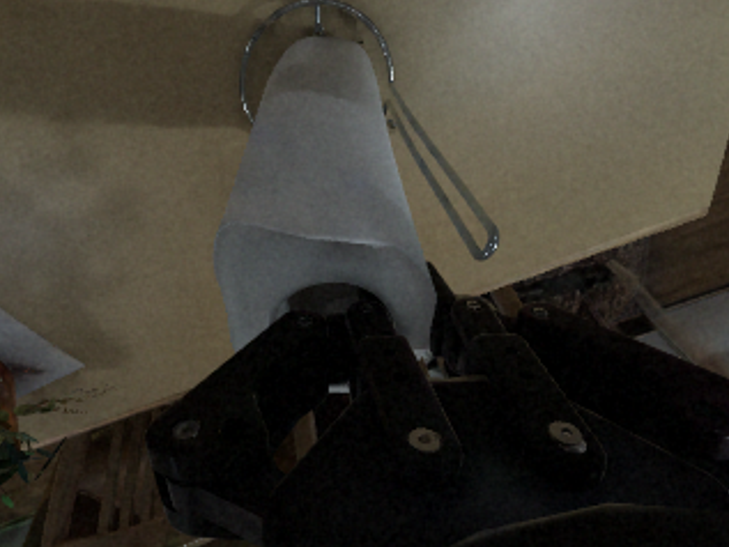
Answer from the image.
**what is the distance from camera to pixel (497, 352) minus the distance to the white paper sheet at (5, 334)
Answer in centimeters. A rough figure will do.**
-38

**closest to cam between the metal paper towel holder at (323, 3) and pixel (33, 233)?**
metal paper towel holder at (323, 3)

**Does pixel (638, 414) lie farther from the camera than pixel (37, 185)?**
No

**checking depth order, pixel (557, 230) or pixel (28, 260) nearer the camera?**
pixel (28, 260)

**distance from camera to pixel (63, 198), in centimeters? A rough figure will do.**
40

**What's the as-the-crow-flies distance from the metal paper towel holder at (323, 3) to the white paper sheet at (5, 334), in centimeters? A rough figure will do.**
52

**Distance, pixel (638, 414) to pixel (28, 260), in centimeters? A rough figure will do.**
54

